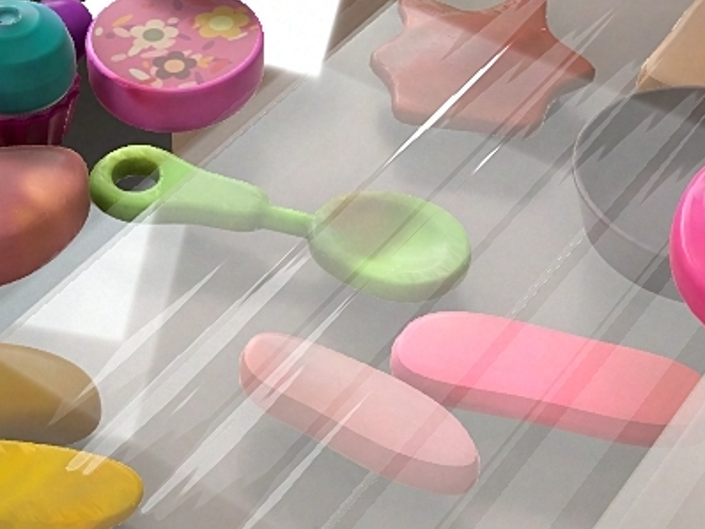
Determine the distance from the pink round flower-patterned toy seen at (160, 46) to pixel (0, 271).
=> 0.082 meters
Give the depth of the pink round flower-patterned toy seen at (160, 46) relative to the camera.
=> 0.393 meters
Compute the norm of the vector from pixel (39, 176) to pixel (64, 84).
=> 0.028 meters
